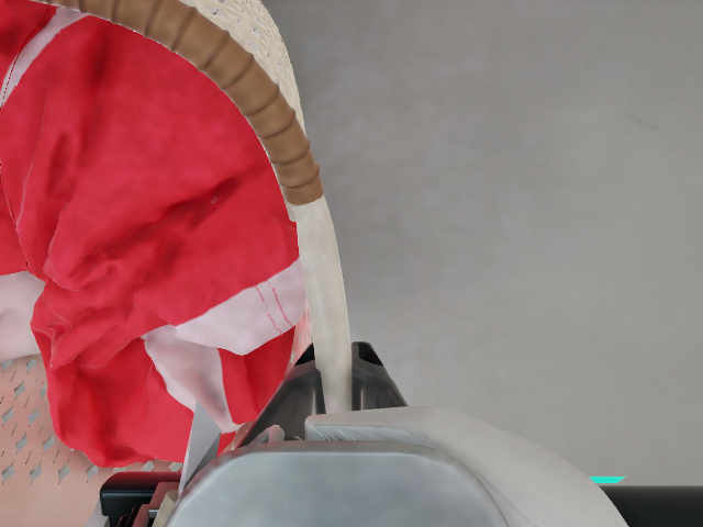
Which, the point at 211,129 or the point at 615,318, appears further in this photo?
the point at 615,318

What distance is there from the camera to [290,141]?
169 mm

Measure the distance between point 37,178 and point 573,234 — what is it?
0.31 metres

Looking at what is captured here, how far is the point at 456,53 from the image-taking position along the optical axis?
1.247ft

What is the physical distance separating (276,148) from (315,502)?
0.10 metres

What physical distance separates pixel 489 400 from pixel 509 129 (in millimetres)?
211

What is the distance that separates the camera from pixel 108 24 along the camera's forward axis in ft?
0.86

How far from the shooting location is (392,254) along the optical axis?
0.45m

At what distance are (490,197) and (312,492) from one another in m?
0.35

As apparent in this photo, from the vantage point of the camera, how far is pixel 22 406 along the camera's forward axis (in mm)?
341

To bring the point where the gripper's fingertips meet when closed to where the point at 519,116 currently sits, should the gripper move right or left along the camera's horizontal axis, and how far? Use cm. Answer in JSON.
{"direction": "right", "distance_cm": 9.9}

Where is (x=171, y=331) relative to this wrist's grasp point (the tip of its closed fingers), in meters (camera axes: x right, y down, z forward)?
(-0.068, -0.004, 0.073)

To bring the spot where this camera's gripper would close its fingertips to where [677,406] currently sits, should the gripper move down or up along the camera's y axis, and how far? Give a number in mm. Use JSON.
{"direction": "down", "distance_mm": 74}

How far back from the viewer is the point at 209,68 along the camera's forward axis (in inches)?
6.25

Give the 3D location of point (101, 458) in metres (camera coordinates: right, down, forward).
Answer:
(-0.107, 0.084, 0.306)

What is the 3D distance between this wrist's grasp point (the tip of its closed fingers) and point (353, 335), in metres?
0.27

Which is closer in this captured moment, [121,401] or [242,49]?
[242,49]

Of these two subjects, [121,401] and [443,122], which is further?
[443,122]

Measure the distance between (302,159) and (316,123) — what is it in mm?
236

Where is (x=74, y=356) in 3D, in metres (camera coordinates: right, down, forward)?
(-0.111, 0.037, 0.285)

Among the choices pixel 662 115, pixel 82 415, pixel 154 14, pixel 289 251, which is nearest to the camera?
pixel 154 14

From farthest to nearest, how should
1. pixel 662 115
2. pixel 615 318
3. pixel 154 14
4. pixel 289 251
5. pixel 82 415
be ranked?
pixel 615 318 > pixel 662 115 > pixel 82 415 > pixel 289 251 > pixel 154 14

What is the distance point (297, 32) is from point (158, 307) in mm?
180

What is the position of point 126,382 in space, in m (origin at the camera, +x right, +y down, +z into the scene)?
(-0.101, 0.054, 0.321)

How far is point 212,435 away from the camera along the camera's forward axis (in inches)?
3.98

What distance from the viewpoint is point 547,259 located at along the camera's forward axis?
452 millimetres

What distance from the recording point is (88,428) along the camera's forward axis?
0.31 meters
